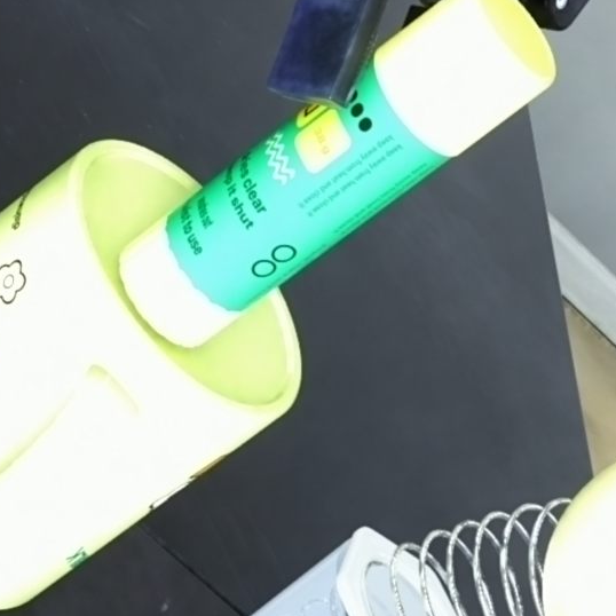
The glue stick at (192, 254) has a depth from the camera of six hundred thirty-two millimetres.
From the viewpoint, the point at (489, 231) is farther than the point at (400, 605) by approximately six hundred twenty-seven millimetres.
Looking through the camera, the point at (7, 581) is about six hundred eighty-four millimetres away.
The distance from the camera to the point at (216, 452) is six hundred sixty-seven millimetres.
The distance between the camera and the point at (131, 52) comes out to one thousand one hundred twenty-seven millimetres.
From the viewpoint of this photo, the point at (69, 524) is six hundred seventy-one millimetres away.
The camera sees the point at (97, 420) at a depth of six hundred twenty-eight millimetres.
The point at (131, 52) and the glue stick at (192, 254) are five hundred six millimetres apart.
